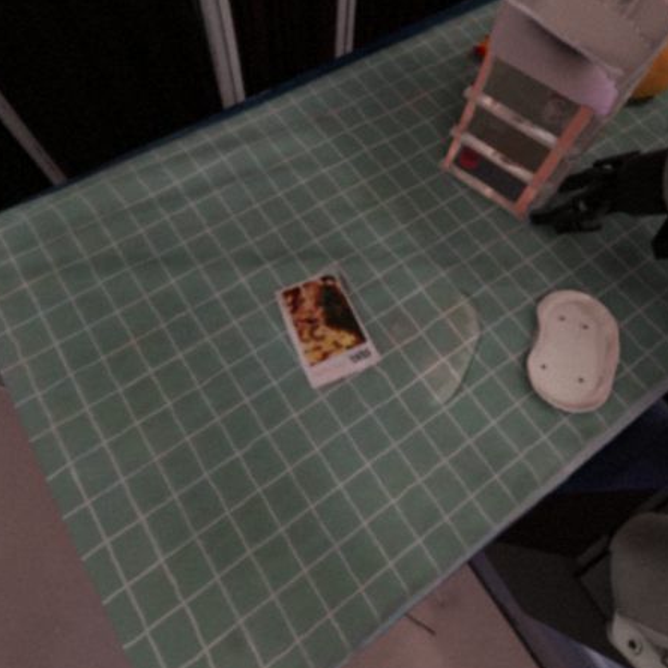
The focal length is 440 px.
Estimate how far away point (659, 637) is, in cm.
41.0
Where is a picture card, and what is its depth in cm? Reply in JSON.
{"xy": [312, 326], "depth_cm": 55.7}
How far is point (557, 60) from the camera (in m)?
0.454
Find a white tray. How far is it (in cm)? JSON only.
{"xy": [565, 365], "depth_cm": 55.6}
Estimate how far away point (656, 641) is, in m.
0.421
